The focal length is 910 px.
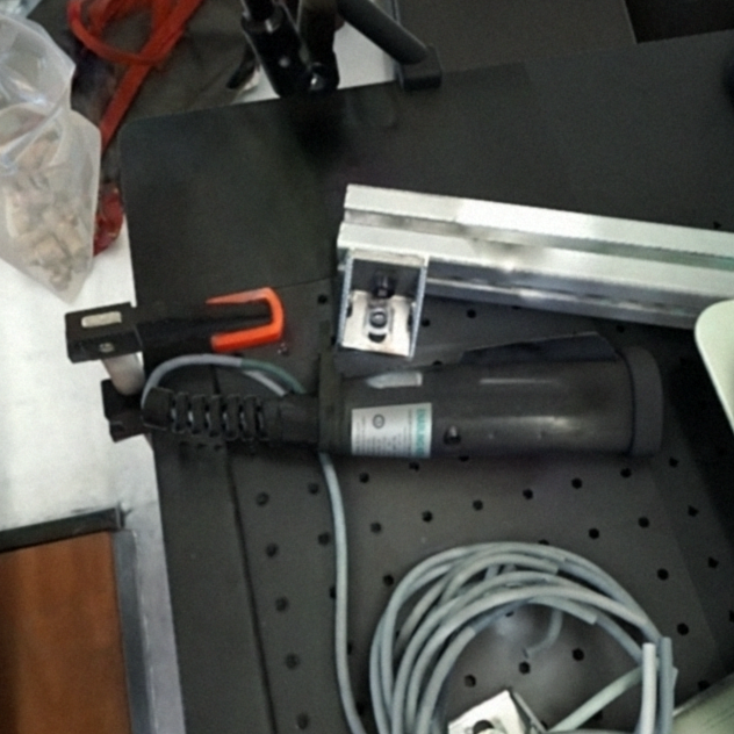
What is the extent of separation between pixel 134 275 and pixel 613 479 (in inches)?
10.95

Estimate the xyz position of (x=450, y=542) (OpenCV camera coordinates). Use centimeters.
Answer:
(3.9, 8.3, 43.6)

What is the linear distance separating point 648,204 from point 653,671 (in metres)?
0.285

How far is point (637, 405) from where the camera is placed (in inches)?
16.91

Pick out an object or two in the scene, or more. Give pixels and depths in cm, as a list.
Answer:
- enabling switch (546,375): 43.2 cm

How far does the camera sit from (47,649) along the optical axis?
104.1cm

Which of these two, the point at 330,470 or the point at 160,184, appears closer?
the point at 330,470

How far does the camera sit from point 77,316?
44.4cm

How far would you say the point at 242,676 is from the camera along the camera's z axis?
42.1 centimetres

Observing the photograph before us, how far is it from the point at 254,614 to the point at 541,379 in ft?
0.564

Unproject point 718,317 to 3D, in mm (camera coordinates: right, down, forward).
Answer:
(170, -24, 440)

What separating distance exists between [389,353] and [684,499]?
162 mm

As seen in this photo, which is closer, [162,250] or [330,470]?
[330,470]

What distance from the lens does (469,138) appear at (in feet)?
1.806

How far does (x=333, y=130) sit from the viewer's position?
55.1cm

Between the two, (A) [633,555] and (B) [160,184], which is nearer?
(A) [633,555]

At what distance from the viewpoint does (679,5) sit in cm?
134.2

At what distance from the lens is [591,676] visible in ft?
1.356
